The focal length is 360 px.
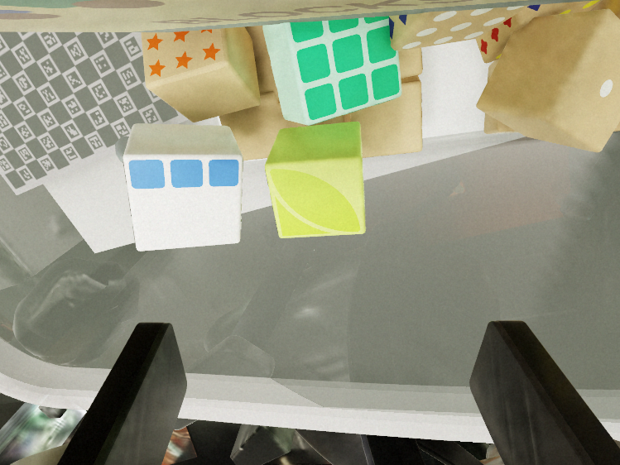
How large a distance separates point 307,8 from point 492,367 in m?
0.109

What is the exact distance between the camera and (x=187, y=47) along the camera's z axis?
21.5 cm

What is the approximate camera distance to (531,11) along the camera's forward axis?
207mm

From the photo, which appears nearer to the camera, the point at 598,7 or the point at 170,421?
the point at 170,421

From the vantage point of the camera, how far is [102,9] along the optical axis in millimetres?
85

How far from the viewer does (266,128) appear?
11.92 inches

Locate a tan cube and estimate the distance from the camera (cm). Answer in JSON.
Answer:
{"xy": [582, 78], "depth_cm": 18.2}

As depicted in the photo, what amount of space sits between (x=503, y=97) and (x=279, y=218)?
0.149m

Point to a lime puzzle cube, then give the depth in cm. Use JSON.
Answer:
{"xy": [319, 158], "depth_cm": 20.3}

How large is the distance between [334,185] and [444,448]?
0.941ft

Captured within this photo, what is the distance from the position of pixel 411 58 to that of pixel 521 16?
6.9cm

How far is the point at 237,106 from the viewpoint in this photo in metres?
0.256

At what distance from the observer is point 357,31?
7.29 inches

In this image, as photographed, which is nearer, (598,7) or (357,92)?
(357,92)

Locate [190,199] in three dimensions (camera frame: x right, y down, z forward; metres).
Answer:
(-0.064, -0.018, 0.195)

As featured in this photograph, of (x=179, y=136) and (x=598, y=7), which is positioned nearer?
(x=179, y=136)

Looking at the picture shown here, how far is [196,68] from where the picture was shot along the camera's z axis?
0.211 m

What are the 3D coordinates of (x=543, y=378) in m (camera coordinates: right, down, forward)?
(0.040, 0.025, 0.063)

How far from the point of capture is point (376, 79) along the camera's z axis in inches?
7.77
